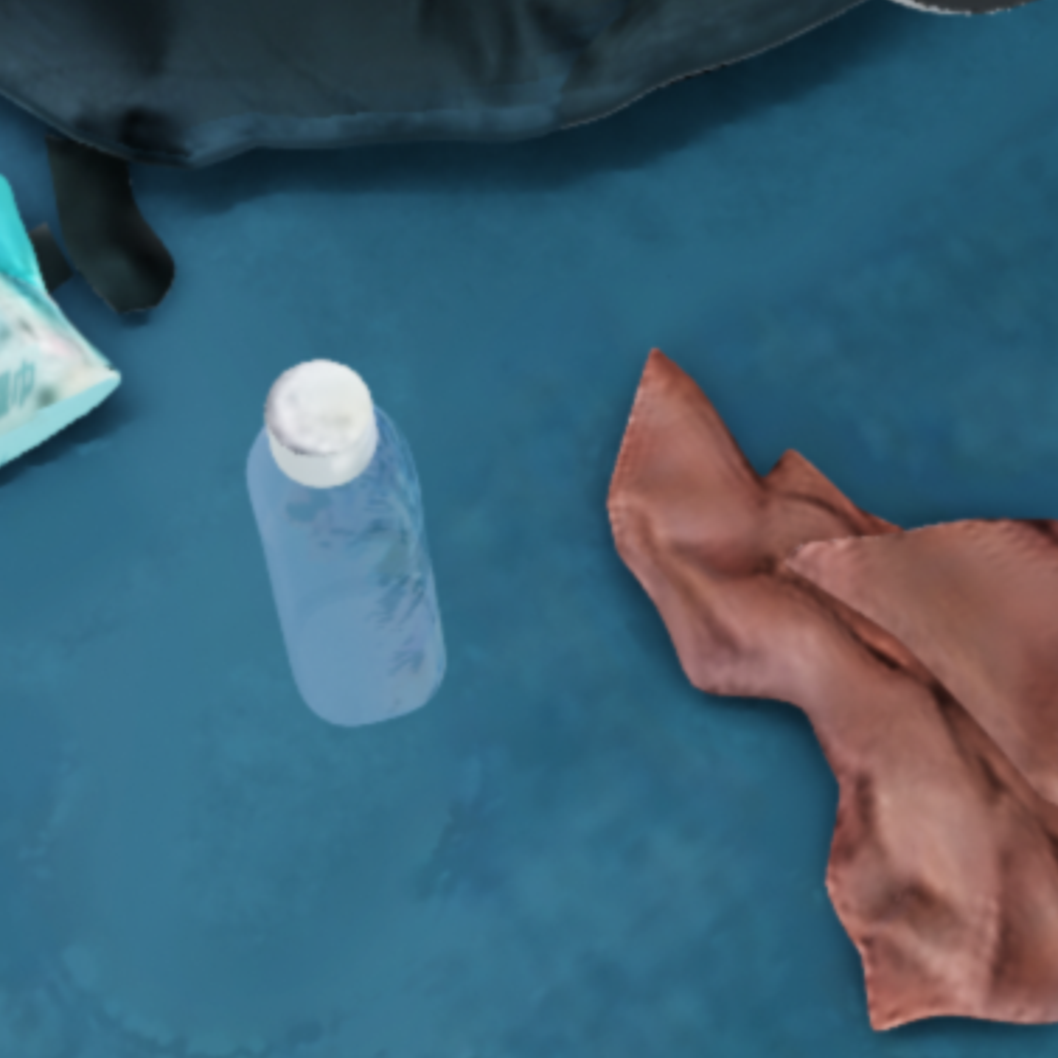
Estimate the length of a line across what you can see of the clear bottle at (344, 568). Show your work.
Actual span ≈ 4.7 cm
Edges: (272, 583), (428, 551)
Span in the image = √((428 - 272)² + (583 - 551)²) = 159 px
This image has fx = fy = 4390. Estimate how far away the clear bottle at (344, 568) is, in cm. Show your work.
Depth = focal length × actual span / span in the image = 4390 × 4.7 / 159 = 129.8 cm
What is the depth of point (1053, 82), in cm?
147.4
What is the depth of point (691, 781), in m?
1.373
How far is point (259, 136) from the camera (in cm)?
146.4
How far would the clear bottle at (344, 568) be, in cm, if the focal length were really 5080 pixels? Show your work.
Depth = focal length × actual span / span in the image = 5080 × 4.7 / 159 = 150.2 cm
